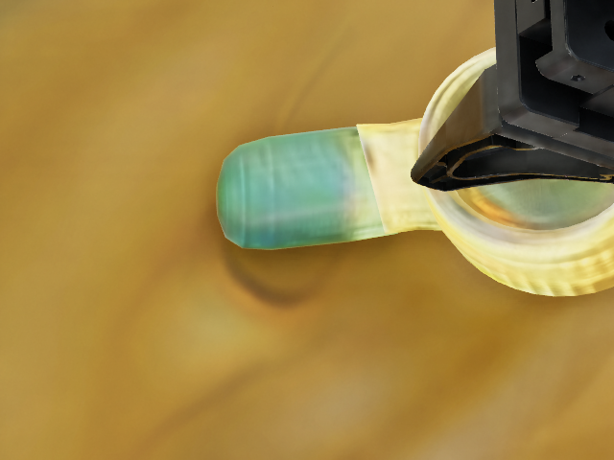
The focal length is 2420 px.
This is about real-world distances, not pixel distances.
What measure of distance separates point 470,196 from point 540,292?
0.039 meters

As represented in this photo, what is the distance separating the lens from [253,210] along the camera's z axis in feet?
2.556

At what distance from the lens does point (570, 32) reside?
0.616 meters

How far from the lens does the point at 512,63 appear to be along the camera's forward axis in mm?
630

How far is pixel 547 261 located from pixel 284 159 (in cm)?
9.4

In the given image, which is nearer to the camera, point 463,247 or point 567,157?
point 567,157

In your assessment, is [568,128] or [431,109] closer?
[568,128]

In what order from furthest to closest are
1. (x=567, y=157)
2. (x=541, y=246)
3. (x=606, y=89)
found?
1. (x=541, y=246)
2. (x=567, y=157)
3. (x=606, y=89)

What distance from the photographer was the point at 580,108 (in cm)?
64.1

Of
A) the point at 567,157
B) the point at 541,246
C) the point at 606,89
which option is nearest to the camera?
the point at 606,89

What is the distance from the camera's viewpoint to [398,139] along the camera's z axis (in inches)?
30.33

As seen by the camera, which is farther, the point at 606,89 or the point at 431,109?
the point at 431,109

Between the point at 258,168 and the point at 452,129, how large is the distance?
12.7cm

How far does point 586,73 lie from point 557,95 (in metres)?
0.014

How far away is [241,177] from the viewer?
0.782 metres

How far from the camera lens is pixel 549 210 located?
0.753m

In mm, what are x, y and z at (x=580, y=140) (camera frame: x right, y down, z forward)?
(73, -24, 642)

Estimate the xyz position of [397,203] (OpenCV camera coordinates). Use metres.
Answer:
(0.029, -0.008, 0.769)

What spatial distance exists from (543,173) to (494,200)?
0.075 meters

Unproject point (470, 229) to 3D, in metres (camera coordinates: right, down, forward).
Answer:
(0.051, 0.000, 0.750)

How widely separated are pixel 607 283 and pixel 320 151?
0.101m

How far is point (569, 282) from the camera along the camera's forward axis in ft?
2.485

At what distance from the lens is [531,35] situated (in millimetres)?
632
